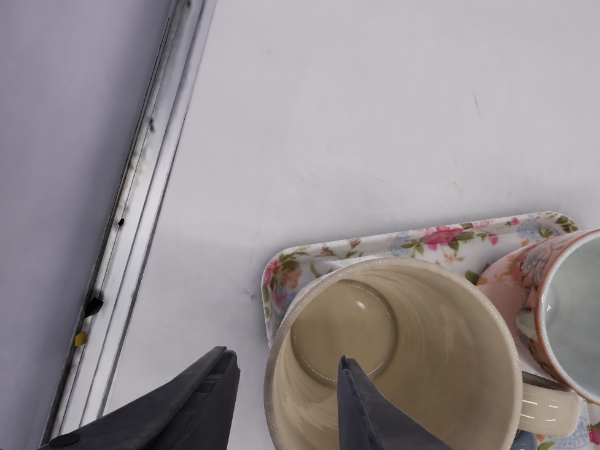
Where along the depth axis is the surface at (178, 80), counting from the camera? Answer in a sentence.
The image puts the surface at (178, 80) at a depth of 36.0 cm.
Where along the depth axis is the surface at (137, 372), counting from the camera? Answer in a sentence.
The image puts the surface at (137, 372) at a depth of 29.6 cm.
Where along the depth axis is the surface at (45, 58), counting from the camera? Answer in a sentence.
The image puts the surface at (45, 58) at a depth of 22.2 cm.
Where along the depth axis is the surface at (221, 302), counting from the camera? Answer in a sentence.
The image puts the surface at (221, 302) at a depth of 30.2 cm.
